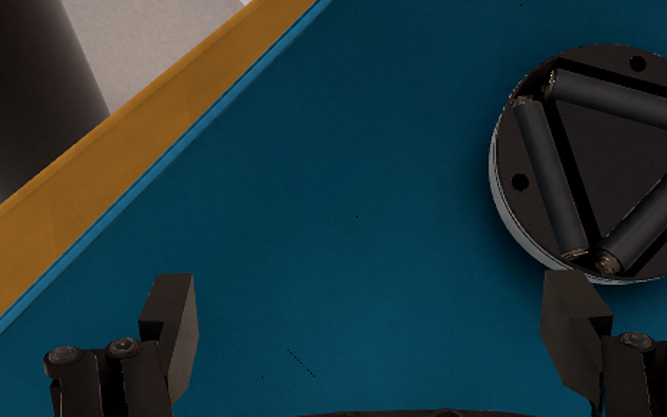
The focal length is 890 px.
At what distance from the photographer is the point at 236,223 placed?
25.1 cm

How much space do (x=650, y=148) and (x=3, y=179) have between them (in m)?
0.497

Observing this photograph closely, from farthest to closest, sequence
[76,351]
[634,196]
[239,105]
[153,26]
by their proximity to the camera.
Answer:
1. [153,26]
2. [239,105]
3. [634,196]
4. [76,351]

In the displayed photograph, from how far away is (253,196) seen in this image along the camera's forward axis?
0.832ft

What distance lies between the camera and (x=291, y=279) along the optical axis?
0.248 m

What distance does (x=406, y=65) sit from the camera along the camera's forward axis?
268mm

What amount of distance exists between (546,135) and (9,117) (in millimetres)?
388

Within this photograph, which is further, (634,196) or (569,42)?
(569,42)

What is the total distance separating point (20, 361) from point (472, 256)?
0.421 ft

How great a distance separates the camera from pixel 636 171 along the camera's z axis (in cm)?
23.9

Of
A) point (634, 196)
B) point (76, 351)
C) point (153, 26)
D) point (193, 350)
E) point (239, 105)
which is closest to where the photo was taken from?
point (76, 351)

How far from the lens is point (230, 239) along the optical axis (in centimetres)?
25.0

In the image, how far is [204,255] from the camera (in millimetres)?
248

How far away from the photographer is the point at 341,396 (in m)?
0.241

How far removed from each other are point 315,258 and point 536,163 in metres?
0.066

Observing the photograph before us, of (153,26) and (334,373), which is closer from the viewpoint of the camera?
(334,373)

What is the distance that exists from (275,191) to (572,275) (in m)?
0.102

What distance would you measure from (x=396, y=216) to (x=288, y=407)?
0.204 feet

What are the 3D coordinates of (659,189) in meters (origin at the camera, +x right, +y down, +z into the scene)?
(0.087, -0.005, 0.241)

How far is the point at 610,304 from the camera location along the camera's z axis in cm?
25.5

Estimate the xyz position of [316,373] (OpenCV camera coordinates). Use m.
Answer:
(-0.005, 0.045, 0.242)

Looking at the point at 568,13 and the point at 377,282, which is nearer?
the point at 377,282

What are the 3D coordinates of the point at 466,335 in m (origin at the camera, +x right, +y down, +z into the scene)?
(0.037, 0.036, 0.249)
